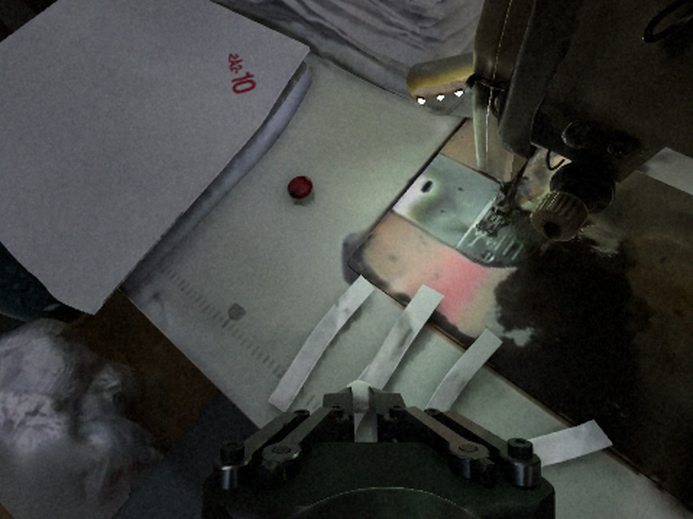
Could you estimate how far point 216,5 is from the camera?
41.1 centimetres

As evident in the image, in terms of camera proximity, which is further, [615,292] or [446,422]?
[615,292]

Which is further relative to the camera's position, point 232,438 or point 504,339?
point 232,438

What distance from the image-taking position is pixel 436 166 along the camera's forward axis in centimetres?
31.7

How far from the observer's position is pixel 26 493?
0.800 m

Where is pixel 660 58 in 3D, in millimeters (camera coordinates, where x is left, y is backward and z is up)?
(-85, -111, 54)

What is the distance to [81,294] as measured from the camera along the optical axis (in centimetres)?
29.1

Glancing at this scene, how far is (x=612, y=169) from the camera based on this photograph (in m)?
0.148

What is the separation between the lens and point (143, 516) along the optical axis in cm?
68.8

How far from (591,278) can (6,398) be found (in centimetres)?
99.9

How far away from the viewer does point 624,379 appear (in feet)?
0.787

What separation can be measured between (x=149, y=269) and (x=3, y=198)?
15.0 centimetres

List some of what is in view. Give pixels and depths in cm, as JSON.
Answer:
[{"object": "white fabric panel", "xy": [75, 104], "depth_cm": 37.7}, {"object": "rounded elongated bar", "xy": [439, 73], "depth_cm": 21.4}, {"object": "short loose strip", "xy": [304, 360], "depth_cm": 26.5}, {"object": "long loose strip", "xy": [401, 337], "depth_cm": 25.9}]

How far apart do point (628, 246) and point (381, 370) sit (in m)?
0.181

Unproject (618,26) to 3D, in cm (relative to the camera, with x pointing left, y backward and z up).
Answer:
(-7.4, -11.2, 6.4)

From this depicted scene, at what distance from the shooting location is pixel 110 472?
2.739ft

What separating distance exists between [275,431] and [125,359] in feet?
3.664
